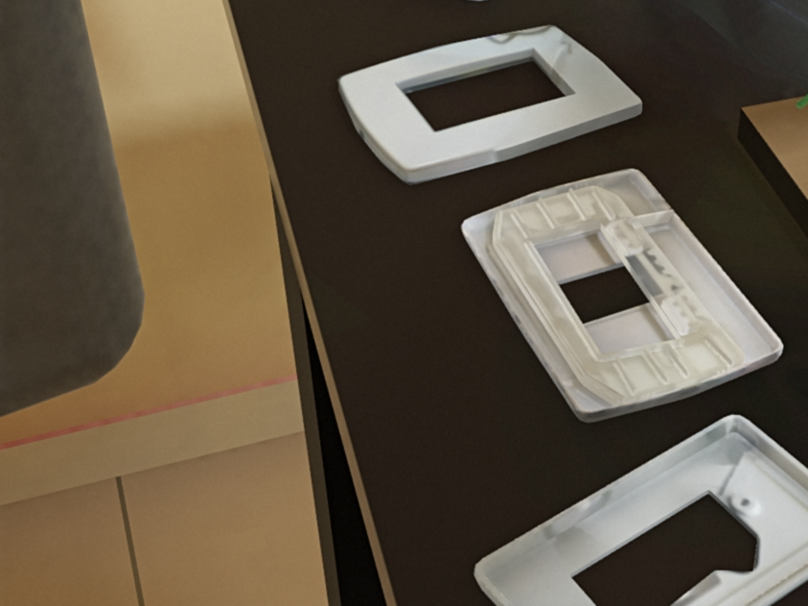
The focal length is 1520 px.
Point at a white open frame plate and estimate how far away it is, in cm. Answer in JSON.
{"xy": [443, 153], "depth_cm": 64.8}
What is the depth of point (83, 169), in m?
0.313
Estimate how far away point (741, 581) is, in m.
0.482
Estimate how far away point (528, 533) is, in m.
0.491
